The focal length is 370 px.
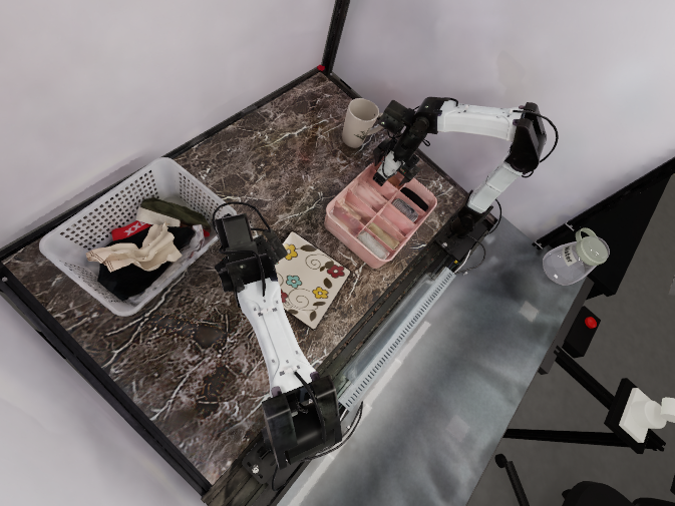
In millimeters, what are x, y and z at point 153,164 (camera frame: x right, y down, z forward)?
(-459, -219, 931)

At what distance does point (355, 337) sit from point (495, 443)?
1.495ft

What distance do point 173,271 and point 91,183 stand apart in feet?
1.078

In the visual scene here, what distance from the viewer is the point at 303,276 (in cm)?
100.9

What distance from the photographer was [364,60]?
1293 mm

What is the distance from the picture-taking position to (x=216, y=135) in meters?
1.135

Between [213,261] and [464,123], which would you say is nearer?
[464,123]

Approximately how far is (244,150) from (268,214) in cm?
23.1

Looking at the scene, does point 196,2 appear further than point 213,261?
No

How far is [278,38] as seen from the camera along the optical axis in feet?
3.634

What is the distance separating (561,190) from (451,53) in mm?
514

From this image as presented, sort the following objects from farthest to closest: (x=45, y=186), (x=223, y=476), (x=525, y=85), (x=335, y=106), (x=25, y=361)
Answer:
(x=335, y=106) → (x=525, y=85) → (x=45, y=186) → (x=223, y=476) → (x=25, y=361)

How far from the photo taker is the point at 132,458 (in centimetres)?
64.7

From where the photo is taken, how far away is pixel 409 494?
850 mm

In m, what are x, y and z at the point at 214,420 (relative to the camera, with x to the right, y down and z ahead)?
(-0.279, 0.379, 0.827)

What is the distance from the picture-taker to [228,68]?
103.7 centimetres

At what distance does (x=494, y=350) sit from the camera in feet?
3.456
